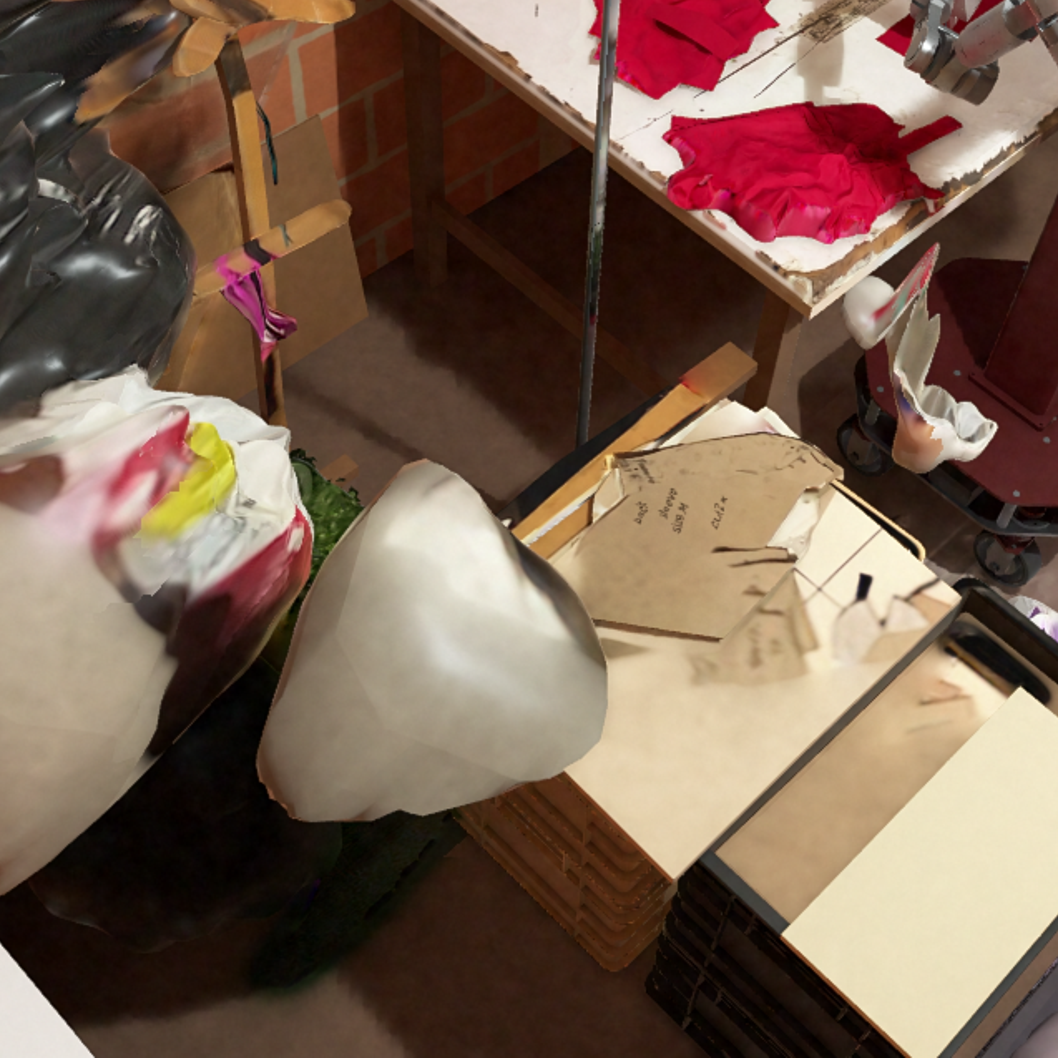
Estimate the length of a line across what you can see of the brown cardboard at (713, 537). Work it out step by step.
Actual size: about 25.8 cm
Edges: (622, 489), (784, 574)
Apparent size = sqrt((784 - 622)^2 + (574 - 489)^2) = 183 px
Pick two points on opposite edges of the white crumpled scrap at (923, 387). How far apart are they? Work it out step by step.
Actual size: about 29.5 cm
Edges: (892, 289), (946, 458)
Apparent size = sqrt((946 - 892)^2 + (458 - 289)^2) = 177 px
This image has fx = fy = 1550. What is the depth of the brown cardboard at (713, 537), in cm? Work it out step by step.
Depth = focal length * actual size / apparent size = 1550 * 25.8 / 183 = 218.5 cm
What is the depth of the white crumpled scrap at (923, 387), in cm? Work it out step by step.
Depth = focal length * actual size / apparent size = 1550 * 29.5 / 177 = 258.3 cm
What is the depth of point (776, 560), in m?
2.16
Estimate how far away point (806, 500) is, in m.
2.25
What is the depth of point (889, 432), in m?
2.87
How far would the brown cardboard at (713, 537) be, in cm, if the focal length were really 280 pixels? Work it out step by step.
Depth = focal length * actual size / apparent size = 280 * 25.8 / 183 = 39.5 cm
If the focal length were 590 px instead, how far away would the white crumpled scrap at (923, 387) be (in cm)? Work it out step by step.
Depth = focal length * actual size / apparent size = 590 * 29.5 / 177 = 98.3 cm
